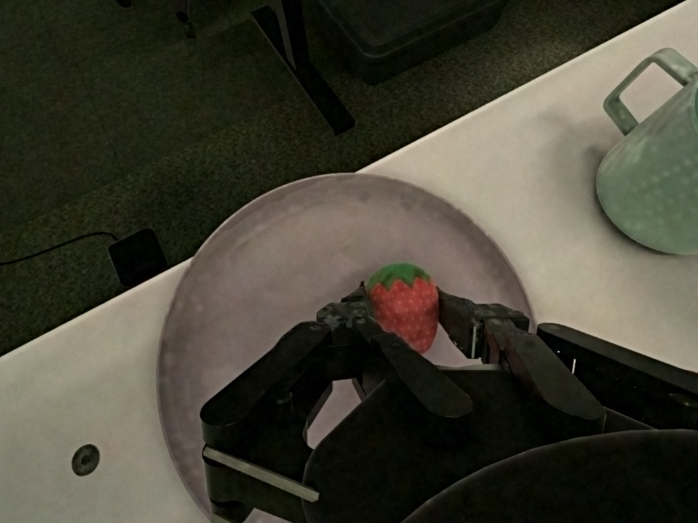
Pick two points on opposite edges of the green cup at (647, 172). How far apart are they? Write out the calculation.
Real size ≈ 14.0 cm
Opposite edges: (647, 57), (647, 246)
Apparent size = 246 − 57 = 189 px
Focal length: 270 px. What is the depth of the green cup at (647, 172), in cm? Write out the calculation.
Depth = focal length × real size ÷ apparent size = 270 × 14.0 ÷ 189 = 20.0 cm
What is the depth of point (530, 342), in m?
0.08
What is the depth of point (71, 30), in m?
1.11
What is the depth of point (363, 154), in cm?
93.4
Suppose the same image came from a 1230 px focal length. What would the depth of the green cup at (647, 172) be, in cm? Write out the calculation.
Depth = focal length × real size ÷ apparent size = 1230 × 14.0 ÷ 189 = 91.1 cm
